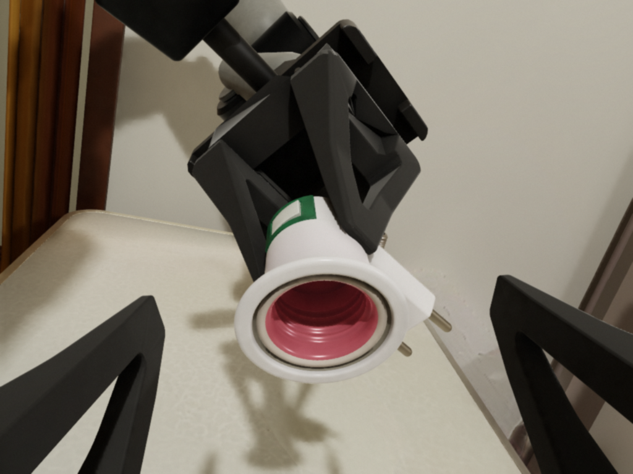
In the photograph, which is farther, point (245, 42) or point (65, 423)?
point (245, 42)

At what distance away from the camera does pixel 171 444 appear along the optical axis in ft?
1.261

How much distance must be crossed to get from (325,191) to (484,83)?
2.536 ft

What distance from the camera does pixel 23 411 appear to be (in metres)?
0.066

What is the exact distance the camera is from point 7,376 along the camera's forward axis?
407 millimetres

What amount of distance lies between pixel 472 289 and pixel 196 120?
697 mm

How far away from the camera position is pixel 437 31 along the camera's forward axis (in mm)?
813

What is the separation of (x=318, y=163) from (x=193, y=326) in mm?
449

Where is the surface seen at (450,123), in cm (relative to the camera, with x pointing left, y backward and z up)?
(-26.5, -87.4, 22.4)

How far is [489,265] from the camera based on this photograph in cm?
99.4

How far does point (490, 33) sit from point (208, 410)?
801mm

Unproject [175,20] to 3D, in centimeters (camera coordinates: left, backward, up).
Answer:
(5.7, -18.0, 8.9)

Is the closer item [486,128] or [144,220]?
[144,220]

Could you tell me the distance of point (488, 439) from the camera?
0.491m

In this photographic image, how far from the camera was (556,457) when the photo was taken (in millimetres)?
93

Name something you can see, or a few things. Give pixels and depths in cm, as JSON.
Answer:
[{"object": "white plug adapter", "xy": [358, 322], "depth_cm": 13.0}]

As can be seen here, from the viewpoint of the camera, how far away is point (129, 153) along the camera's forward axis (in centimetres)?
82.4

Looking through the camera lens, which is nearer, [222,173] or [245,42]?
[222,173]
